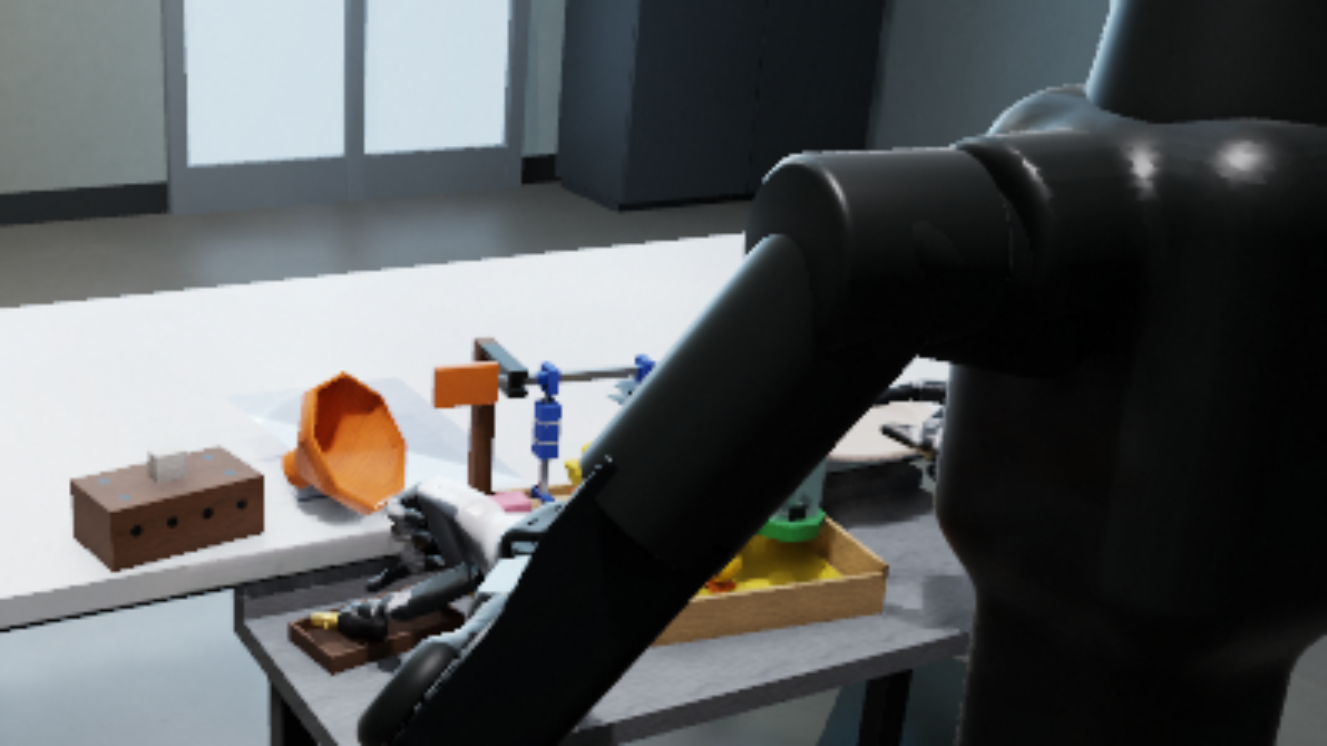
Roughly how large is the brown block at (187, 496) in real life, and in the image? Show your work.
Physical size ≈ 15.1 cm
Edges: (73, 527), (263, 476)
Apparent size = √((263 - 73)² + (527 - 476)²) = 197 px
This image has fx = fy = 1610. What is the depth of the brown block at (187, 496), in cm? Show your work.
Distance = focal length × physical size / apparent size = 1610 × 15.1 / 197 = 123.4 cm
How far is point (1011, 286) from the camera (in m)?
0.722
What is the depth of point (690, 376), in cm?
74.0
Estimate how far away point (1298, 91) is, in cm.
72.9
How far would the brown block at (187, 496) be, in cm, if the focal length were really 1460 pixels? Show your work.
Distance = focal length × physical size / apparent size = 1460 × 15.1 / 197 = 111.9 cm
